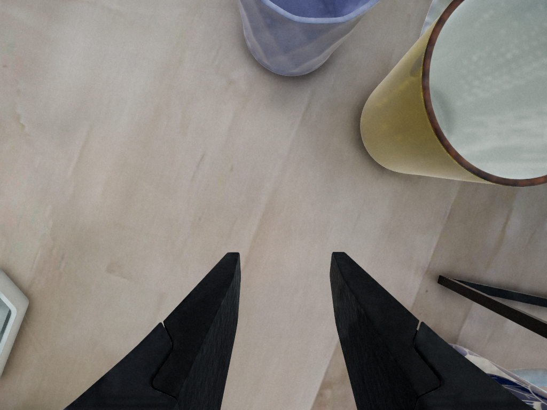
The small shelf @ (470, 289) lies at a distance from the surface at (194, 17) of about 281 mm.
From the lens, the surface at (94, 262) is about 251 mm away.
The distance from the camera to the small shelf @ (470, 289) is 235 mm.
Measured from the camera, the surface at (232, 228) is 257 mm away.
